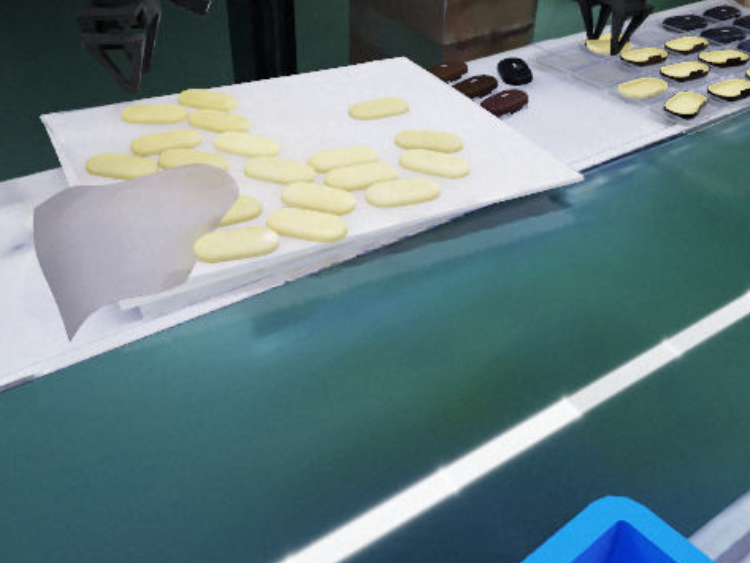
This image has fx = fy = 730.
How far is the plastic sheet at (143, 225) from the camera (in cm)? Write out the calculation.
Actual size ≈ 20.7 cm
Endpoints: (44, 277), (233, 179)
Size in pixels = sqrt((233 - 44)^2 + (277 - 179)^2) = 213 px
Depth = focal length * actual size / size in pixels = 730 * 20.7 / 213 = 70.9 cm
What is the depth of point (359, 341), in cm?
63.7
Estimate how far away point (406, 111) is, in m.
0.94
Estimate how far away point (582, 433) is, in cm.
55.8
